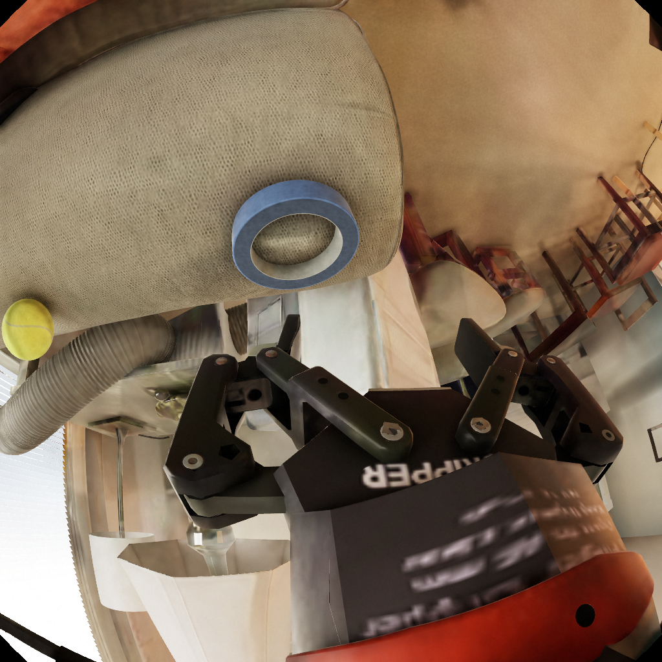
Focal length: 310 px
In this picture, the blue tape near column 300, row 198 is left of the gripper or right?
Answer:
Left, as far as I can tell.
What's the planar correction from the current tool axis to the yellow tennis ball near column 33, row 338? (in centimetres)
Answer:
You'd move 31.4 cm to the left and 2.4 cm down.
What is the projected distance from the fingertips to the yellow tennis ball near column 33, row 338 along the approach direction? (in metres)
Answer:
Approx. 0.023 m.
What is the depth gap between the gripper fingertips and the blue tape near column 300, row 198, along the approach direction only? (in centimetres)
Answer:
6.7 cm from the fingertips.
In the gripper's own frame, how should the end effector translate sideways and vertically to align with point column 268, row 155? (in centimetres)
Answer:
In the end effector's frame, pointing the fingers straight at point column 268, row 155 calls for a shift of 7.4 cm to the left and 9.9 cm up.
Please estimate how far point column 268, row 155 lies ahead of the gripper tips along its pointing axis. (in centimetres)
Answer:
9.0 cm more.
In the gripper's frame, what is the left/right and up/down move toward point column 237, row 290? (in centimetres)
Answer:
To line the gripper up with point column 237, row 290 in its own frame, it should move 12.2 cm to the left and 2.9 cm down.
